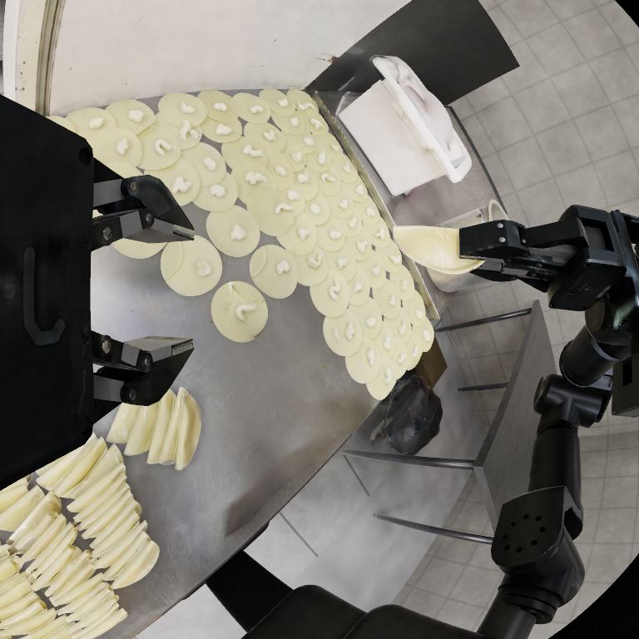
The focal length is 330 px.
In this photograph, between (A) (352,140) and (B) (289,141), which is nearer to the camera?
(B) (289,141)

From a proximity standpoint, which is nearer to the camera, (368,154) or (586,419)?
(586,419)

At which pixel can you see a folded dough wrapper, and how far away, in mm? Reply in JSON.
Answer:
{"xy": [426, 249], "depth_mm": 251}

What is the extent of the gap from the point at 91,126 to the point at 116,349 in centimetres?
45.2

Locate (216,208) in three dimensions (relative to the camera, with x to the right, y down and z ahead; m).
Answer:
(-0.153, -0.166, 0.457)

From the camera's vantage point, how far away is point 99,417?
94mm

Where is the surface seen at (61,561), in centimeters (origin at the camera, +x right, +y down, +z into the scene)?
(-27.5, 25.8, 20.5)

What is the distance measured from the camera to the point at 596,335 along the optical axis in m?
0.282

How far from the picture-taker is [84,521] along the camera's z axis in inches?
9.81

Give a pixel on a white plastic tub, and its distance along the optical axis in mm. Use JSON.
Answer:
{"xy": [393, 145], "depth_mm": 653}

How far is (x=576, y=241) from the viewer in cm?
18.5

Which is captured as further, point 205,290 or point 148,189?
point 205,290

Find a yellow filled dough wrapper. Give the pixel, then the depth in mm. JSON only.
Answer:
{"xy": [189, 265], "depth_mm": 417}

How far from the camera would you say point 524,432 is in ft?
4.416

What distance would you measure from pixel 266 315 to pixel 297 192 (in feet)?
0.792

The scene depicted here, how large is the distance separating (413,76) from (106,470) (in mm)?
957

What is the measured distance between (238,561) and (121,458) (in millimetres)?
609

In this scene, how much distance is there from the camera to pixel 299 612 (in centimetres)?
31.1

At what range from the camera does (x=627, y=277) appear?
0.177m

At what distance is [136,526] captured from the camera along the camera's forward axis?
0.948ft
